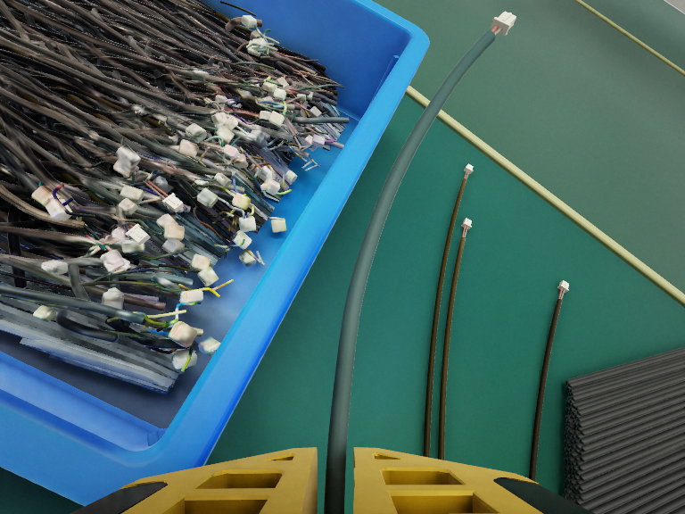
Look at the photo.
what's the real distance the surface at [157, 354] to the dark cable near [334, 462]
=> 0.111 meters
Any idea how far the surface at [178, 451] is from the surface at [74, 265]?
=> 0.099 meters
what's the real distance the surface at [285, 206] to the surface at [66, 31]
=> 0.153 meters
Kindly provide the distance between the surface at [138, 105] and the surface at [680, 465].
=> 0.355 meters
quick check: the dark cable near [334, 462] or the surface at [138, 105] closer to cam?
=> the dark cable near [334, 462]
